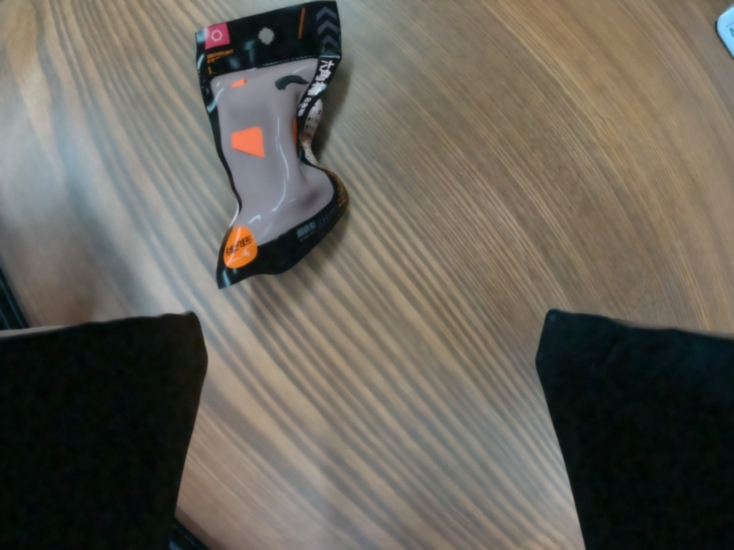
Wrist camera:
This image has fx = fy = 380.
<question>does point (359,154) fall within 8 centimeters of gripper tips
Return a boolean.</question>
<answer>False</answer>
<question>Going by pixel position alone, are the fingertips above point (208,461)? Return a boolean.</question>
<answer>True.</answer>
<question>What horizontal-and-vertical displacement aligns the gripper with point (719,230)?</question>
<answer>25.3 centimeters to the right and 0.4 centimeters up.</answer>
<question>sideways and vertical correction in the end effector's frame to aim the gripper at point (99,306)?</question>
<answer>15.8 centimeters to the left and 4.1 centimeters down.</answer>
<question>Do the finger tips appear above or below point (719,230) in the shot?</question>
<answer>Below.</answer>
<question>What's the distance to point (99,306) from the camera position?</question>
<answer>~18.2 centimeters.</answer>
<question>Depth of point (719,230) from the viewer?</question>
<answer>~18.8 centimeters.</answer>
